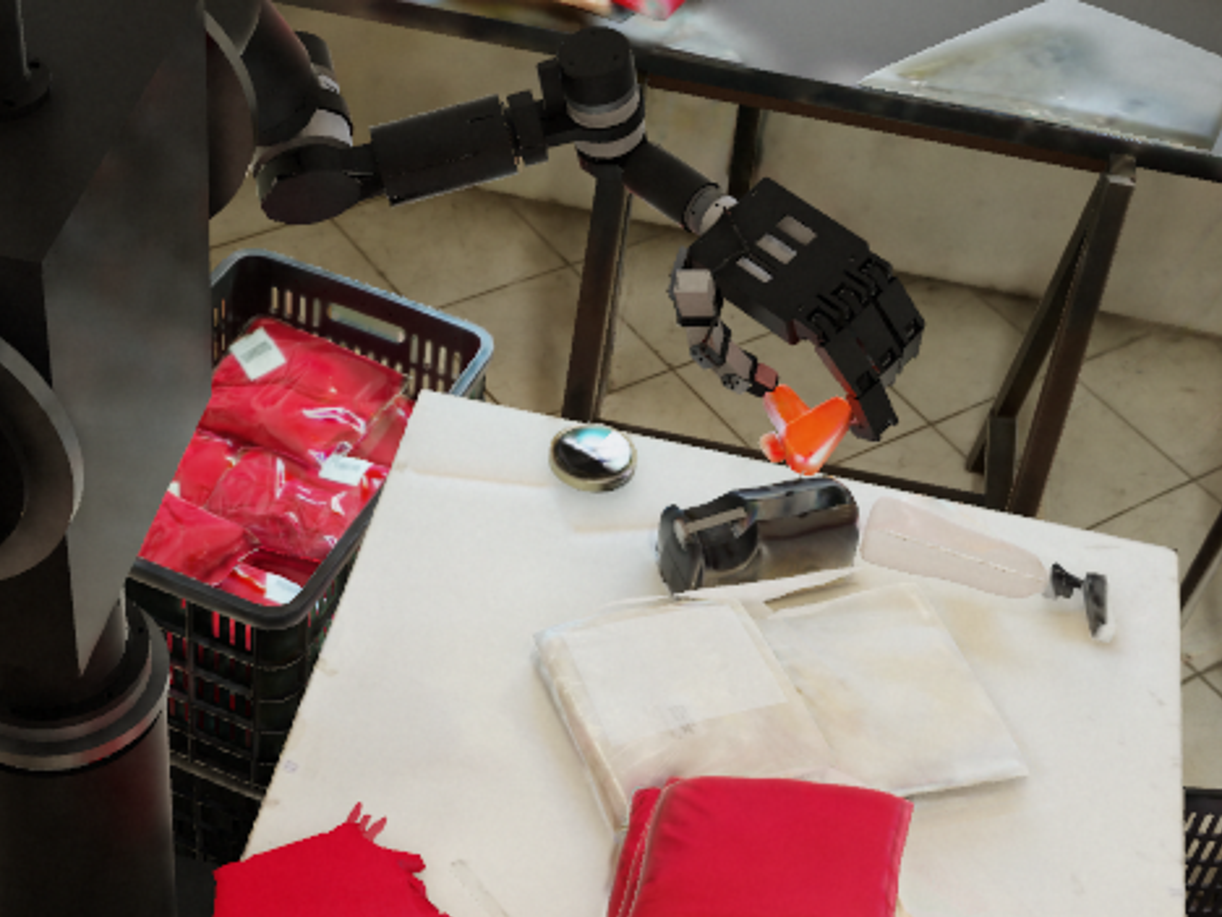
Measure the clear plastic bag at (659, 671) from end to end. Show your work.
Real size ≈ 15.5 cm
Edges: (588, 690), (754, 647)
Apparent size = √((754 - 588)² + (690 - 647)²) = 171 px
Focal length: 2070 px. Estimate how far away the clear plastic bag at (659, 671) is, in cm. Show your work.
Distance = focal length · real size / apparent size = 2070 · 15.5 / 171 = 187.6 cm
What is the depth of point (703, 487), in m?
2.091
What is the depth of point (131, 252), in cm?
127.2
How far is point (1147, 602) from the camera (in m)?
2.040
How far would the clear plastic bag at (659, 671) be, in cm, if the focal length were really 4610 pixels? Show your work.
Distance = focal length · real size / apparent size = 4610 · 15.5 / 171 = 417.9 cm
